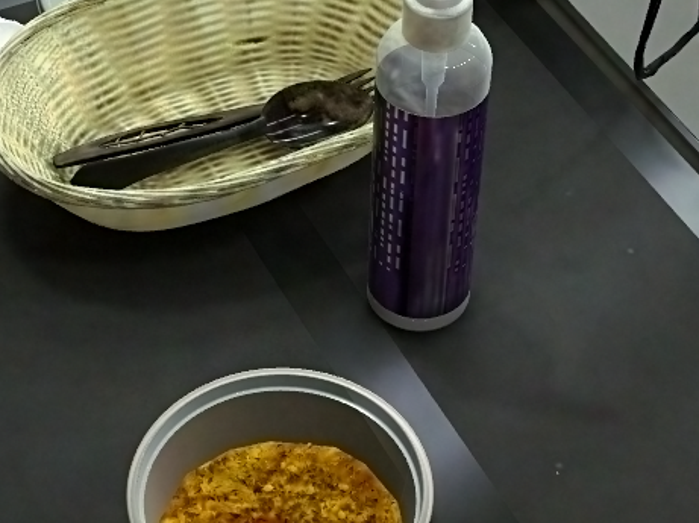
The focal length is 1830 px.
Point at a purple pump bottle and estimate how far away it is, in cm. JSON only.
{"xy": [422, 144], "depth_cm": 73.5}
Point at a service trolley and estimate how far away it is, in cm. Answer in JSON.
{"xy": [669, 167], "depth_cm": 89.6}
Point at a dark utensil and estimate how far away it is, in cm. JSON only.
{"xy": [296, 122], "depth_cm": 89.5}
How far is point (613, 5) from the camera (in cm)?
229.8
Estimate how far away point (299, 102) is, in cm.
89.7
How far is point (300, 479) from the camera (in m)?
0.744
